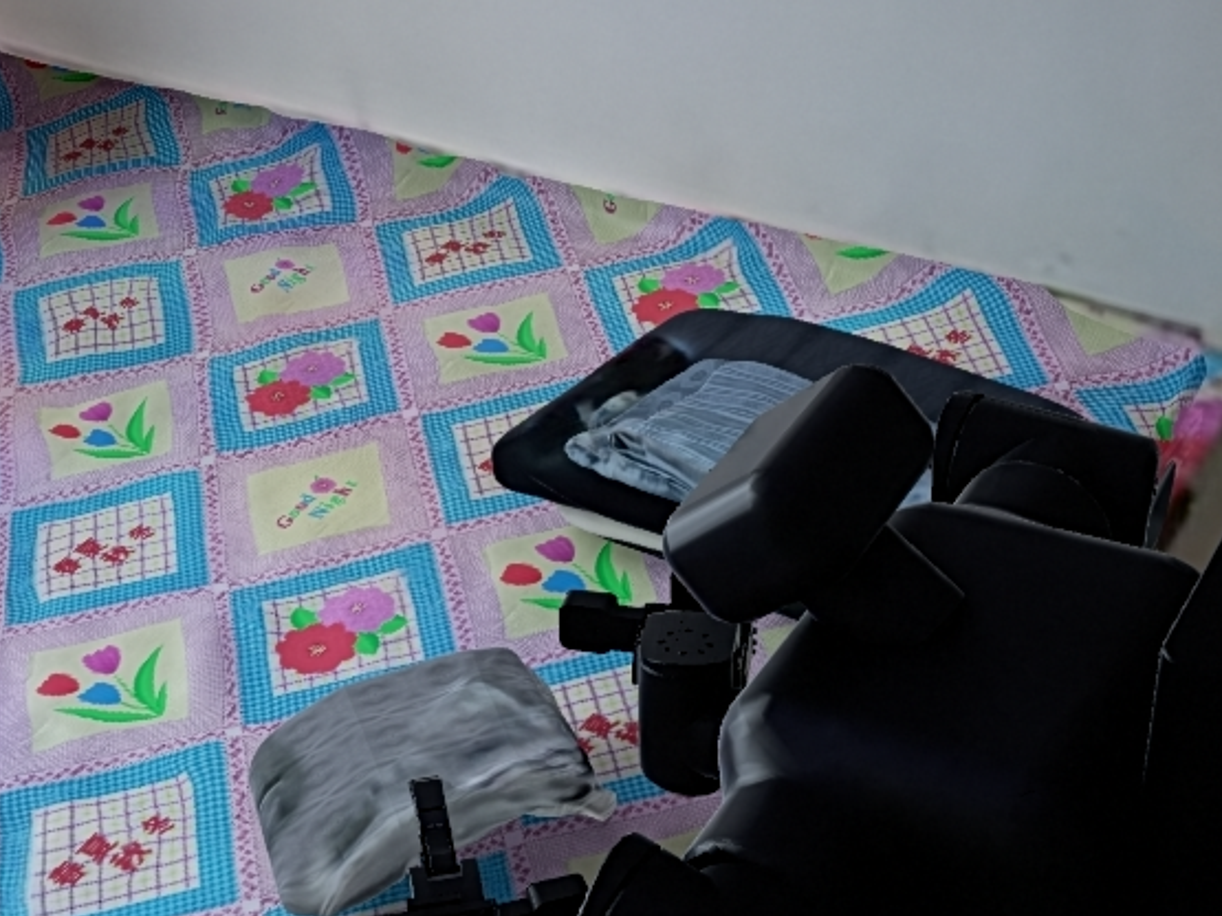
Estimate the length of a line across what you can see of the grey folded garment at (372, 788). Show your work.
Real size ≈ 28.3 cm
Edge pixels: (262, 828), (567, 720)
Size in pixels = √((567 − 262)² + (828 − 720)²) = 324 px
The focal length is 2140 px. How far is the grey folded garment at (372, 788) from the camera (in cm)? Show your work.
Depth = focal length × real size / size in pixels = 2140 × 28.3 / 324 = 186.9 cm
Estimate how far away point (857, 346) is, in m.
2.294
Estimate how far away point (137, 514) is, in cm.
239.5
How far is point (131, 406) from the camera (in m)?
2.589
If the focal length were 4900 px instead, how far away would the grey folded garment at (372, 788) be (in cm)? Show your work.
Depth = focal length × real size / size in pixels = 4900 × 28.3 / 324 = 428.0 cm
